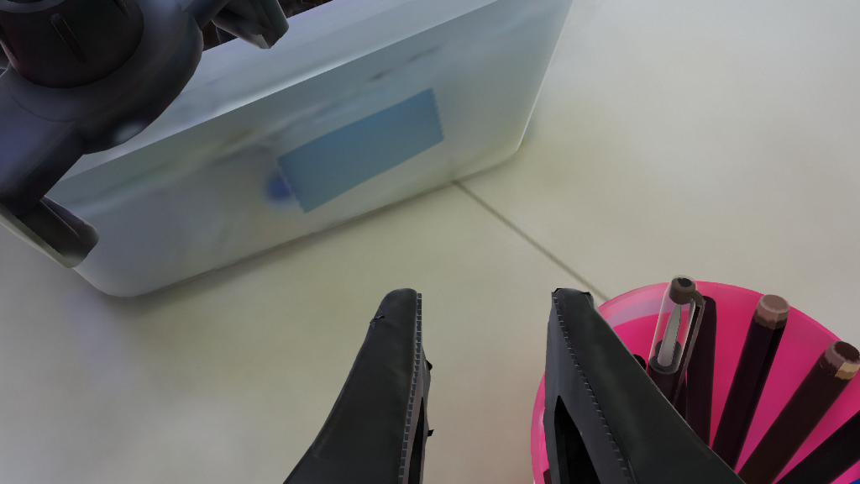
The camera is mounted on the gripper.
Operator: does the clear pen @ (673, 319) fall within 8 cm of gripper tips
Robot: No.
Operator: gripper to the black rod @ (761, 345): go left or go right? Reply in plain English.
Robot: Right, as far as I can tell.
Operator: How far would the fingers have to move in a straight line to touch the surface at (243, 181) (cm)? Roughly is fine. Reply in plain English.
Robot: It's 25 cm.
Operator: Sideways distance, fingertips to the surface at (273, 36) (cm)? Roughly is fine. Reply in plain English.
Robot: 5 cm left, roughly.
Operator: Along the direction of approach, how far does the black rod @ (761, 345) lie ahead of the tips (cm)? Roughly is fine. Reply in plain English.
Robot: I'd say 9 cm.
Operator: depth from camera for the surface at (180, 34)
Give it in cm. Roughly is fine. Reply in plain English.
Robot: 15 cm or so.
